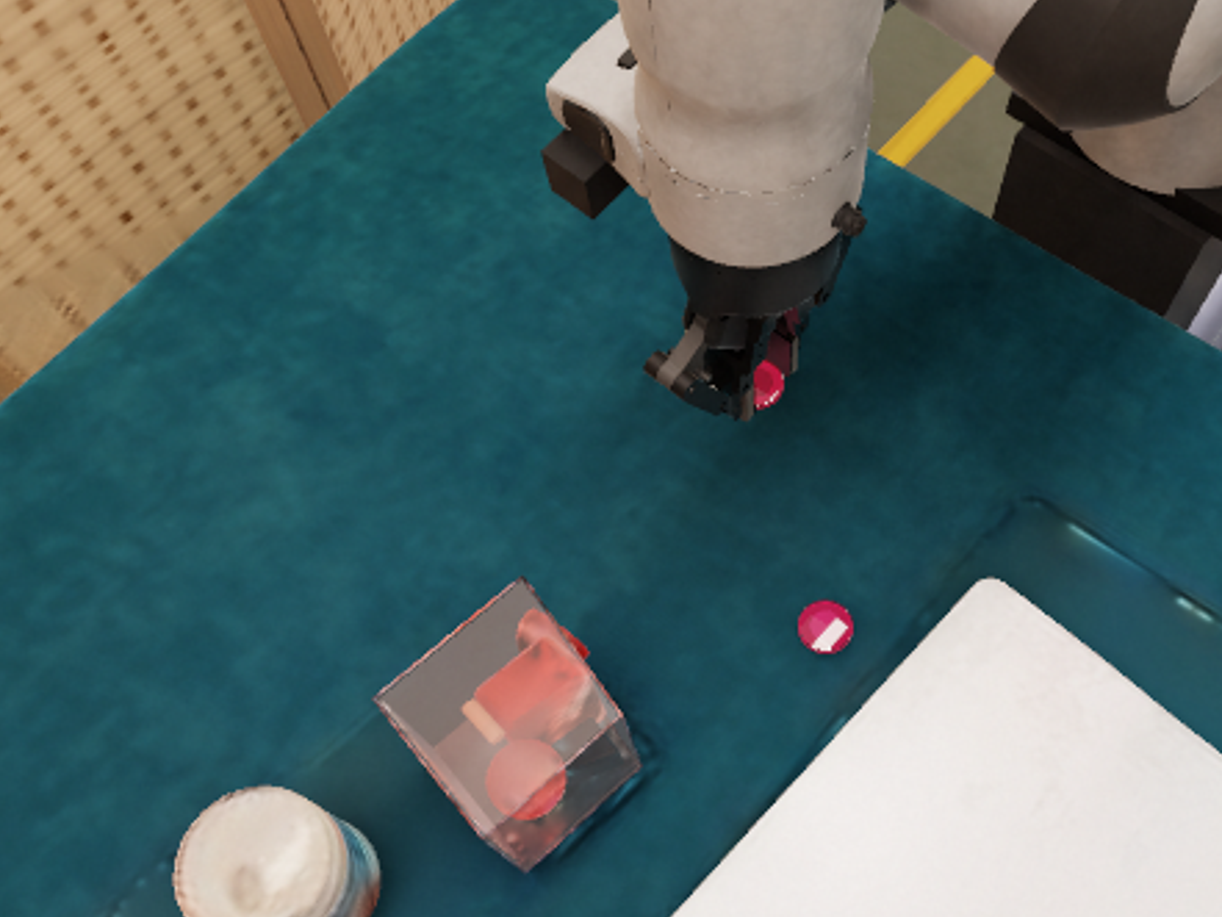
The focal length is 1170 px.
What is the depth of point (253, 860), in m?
0.515
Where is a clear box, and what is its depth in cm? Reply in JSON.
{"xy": [483, 741], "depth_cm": 51.1}
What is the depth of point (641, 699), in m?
0.621
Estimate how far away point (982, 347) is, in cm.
69.6
